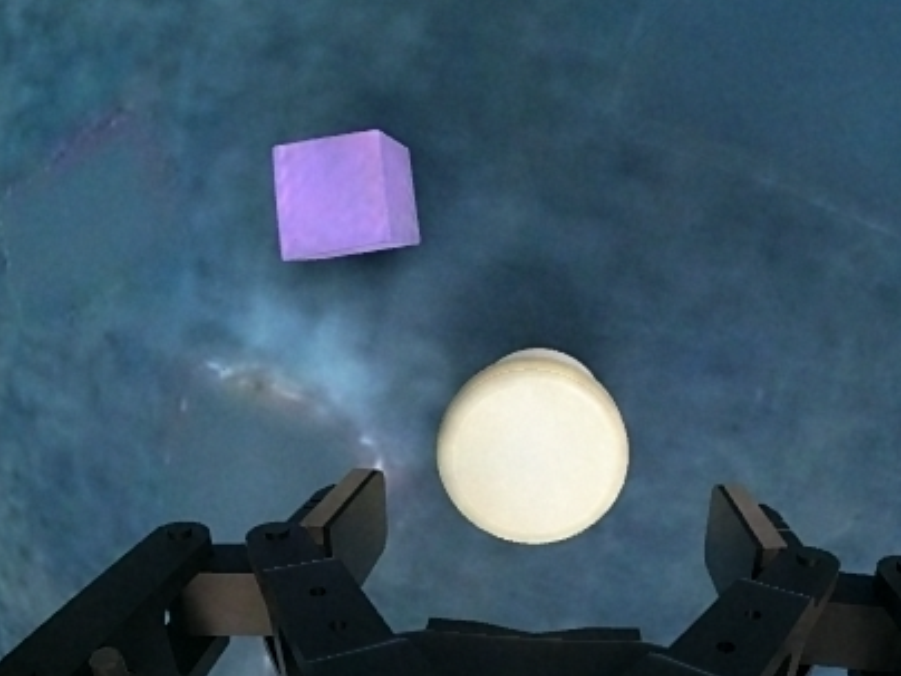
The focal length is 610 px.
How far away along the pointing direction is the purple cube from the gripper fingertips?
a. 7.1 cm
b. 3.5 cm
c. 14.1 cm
b. 3.5 cm
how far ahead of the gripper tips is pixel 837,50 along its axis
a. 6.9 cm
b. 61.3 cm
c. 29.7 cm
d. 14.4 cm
a. 6.9 cm
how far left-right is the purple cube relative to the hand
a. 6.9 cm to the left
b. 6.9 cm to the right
a. 6.9 cm to the left
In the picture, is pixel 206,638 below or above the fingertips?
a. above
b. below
b. below
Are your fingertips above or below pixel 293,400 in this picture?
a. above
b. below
b. below
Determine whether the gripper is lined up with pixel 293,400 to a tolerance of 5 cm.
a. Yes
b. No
b. No
